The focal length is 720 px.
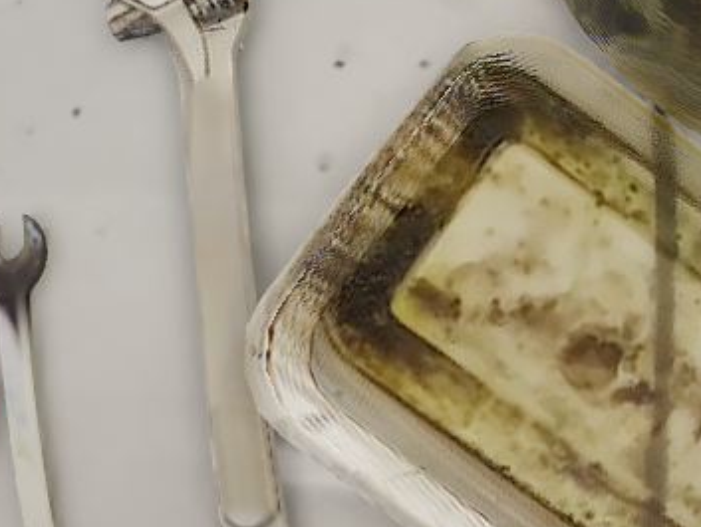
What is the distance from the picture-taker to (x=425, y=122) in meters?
0.181

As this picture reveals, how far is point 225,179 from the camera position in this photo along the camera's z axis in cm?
19.6

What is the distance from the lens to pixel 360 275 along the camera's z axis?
19.5 cm

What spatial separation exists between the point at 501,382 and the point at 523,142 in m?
0.067

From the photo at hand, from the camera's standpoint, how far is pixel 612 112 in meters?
0.180

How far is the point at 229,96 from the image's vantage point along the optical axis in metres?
0.200

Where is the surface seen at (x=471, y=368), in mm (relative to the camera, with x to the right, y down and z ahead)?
(32, 28, 189)

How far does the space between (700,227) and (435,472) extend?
0.335 ft

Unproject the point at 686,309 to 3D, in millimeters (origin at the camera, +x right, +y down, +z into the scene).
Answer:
(94, 11, 186)

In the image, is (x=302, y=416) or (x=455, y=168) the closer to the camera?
(x=302, y=416)

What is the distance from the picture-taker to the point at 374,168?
0.583 feet

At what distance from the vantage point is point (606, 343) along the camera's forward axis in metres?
0.187

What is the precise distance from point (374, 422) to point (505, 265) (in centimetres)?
5.6

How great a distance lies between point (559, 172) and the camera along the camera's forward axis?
19.4 centimetres

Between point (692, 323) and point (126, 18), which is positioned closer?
point (692, 323)

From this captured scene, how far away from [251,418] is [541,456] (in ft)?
0.259
